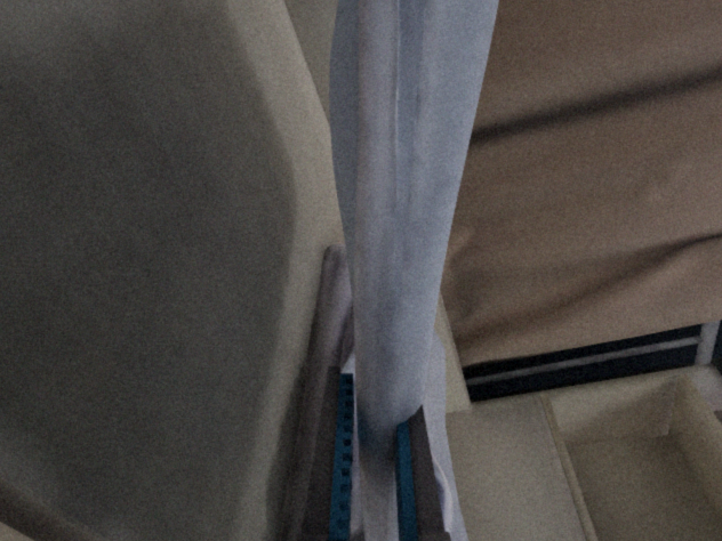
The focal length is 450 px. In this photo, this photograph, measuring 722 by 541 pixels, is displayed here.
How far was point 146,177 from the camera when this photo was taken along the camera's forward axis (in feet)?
0.757

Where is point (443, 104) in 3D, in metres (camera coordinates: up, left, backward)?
(0.025, -0.012, -0.067)

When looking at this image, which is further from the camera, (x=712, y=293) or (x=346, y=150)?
(x=712, y=293)

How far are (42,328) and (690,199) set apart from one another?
3.269 ft

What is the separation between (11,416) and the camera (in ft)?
0.462

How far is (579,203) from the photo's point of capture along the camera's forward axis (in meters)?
0.858

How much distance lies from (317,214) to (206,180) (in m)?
0.232

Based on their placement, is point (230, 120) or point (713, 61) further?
point (713, 61)

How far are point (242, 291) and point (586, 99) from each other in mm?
627

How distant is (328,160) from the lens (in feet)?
2.064

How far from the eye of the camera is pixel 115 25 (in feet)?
0.769

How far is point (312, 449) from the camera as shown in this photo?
314 millimetres

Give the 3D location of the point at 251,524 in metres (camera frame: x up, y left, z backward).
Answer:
(-0.141, 0.060, -0.252)

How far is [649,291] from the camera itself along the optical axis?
0.942 meters

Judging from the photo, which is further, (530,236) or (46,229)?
(530,236)

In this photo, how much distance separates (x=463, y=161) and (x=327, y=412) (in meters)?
0.076

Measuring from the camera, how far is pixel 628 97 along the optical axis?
2.268 feet
